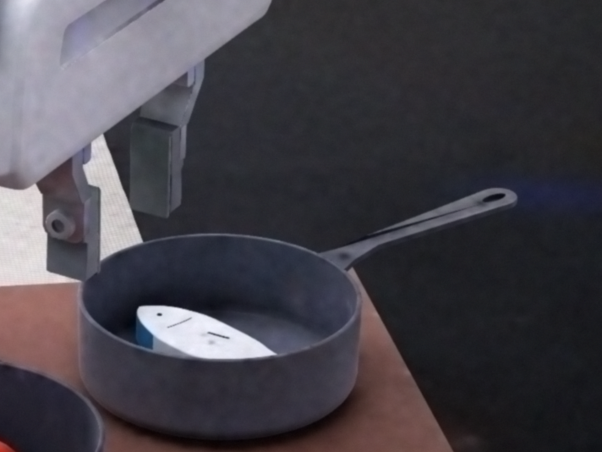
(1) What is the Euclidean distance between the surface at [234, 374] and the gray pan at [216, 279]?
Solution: 0.12 meters
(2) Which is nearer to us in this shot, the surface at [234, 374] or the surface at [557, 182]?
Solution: the surface at [234, 374]
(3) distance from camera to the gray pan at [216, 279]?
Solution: 1.26 meters
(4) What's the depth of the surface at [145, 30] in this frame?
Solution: 1.07 meters
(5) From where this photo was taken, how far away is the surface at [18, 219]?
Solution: 1.45 meters
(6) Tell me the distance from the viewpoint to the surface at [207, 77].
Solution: 1.64 meters
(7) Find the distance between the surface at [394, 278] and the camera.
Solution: 1.41 meters
